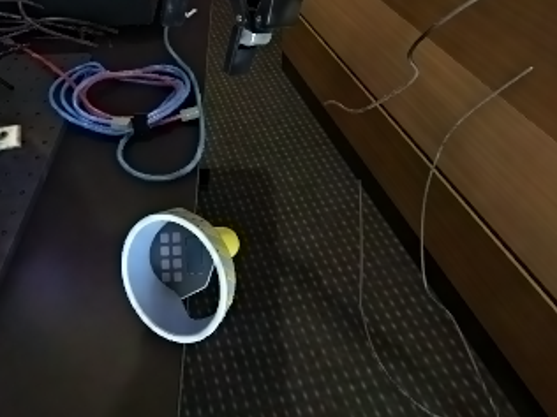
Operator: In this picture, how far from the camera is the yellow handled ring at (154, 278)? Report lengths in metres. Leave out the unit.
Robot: 0.395
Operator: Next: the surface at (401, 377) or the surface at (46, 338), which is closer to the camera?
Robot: surface at (46, 338)
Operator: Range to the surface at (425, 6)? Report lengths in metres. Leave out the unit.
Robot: 1.023
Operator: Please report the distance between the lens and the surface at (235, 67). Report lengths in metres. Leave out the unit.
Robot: 0.351
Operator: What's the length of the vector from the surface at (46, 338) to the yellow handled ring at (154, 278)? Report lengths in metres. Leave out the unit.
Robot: 0.097
